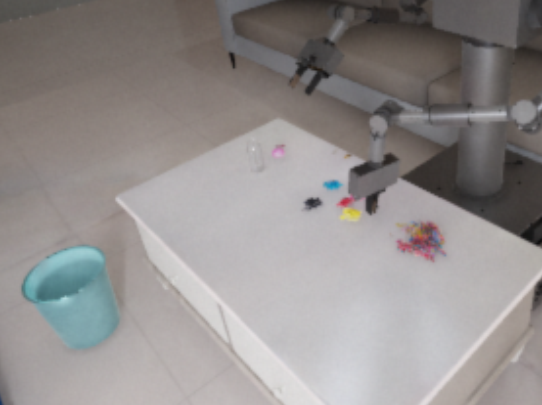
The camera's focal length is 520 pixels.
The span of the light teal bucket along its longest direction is 0.34 metres.
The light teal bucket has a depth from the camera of 1.66 metres.
